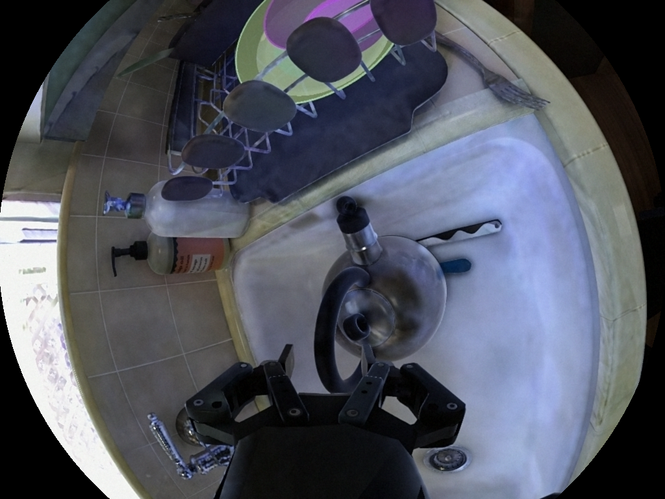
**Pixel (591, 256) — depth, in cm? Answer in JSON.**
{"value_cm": 12.3}

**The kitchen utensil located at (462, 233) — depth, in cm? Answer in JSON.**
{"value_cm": 32.1}

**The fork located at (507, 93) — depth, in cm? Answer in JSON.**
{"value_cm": 13.9}

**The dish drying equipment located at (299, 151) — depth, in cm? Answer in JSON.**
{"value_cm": 24.1}

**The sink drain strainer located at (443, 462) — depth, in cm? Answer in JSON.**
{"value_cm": 33.5}

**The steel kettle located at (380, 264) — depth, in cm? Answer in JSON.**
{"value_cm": 27.0}

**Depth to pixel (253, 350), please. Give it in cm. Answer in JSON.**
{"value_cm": 35.1}

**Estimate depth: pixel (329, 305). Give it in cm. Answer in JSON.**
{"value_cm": 19.2}

